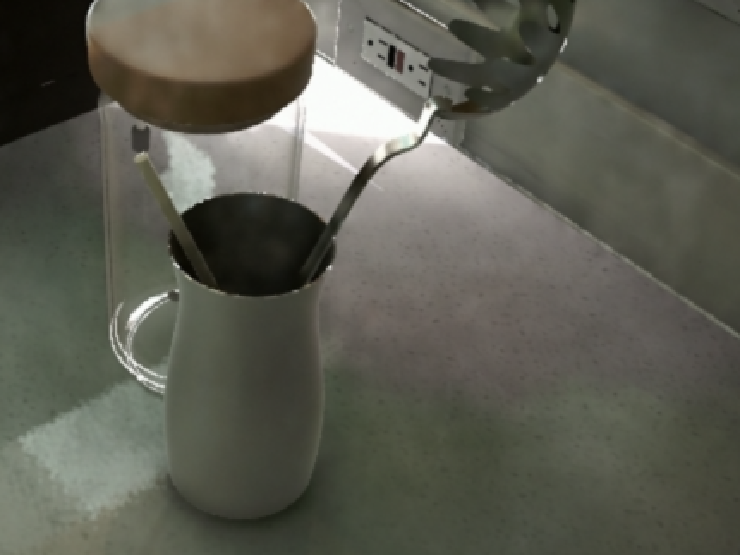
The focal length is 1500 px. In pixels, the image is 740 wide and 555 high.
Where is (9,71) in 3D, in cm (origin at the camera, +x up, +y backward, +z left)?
(12.5, -89.8, 21.8)

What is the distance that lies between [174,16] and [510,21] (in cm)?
18.5

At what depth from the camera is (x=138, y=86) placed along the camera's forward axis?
729 mm

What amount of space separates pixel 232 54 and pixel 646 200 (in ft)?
1.096

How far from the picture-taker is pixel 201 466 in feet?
2.518

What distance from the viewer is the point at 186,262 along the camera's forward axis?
2.444ft

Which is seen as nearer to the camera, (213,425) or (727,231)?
(213,425)

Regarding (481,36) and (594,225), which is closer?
(481,36)

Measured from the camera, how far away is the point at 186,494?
794 mm

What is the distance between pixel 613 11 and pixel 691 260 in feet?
0.535

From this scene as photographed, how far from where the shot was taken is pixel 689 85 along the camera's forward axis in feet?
3.003

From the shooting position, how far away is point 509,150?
1.042 m

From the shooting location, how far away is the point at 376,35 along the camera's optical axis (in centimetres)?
108.3

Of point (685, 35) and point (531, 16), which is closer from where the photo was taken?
point (531, 16)

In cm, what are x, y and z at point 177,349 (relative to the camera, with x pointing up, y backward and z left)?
(-3.6, -74.7, 9.7)

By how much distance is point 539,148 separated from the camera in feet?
3.340

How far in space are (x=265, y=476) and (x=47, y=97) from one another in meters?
0.309
